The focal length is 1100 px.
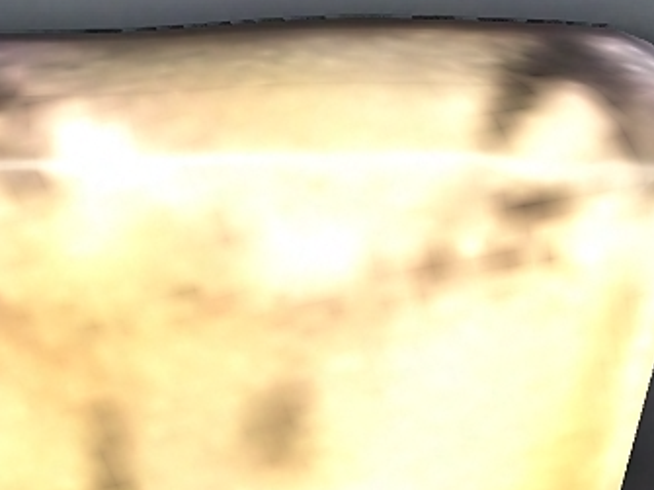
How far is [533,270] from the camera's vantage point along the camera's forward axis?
9.3 cm

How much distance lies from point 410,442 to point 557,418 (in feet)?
0.04

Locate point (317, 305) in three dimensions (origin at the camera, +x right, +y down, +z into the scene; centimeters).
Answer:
(-0.1, 0.5, 9.3)

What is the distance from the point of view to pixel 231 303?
9.4 cm

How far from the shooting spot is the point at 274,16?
0.11 m

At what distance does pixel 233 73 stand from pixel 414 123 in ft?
0.05

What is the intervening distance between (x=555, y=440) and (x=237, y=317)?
32 mm

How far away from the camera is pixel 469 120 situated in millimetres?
89

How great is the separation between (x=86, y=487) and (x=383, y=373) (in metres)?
0.03

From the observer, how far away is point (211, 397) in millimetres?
98

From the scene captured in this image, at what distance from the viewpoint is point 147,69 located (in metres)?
0.10

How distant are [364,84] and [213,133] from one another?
0.01 m

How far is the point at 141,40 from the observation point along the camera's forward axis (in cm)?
10.3

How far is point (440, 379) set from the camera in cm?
9.7

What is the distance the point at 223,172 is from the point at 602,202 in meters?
0.03

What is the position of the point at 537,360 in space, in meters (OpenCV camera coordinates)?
(0.018, 0.010, 0.097)

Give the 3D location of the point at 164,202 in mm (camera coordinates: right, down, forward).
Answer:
(-13, -3, 90)

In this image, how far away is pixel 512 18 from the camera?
0.11 meters
